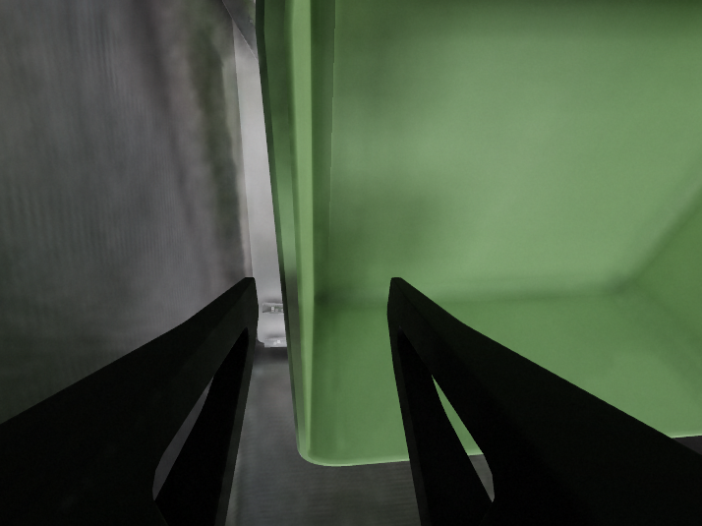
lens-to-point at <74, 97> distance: 0.08 m
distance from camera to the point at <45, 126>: 0.07 m
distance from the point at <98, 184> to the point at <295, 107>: 0.08 m
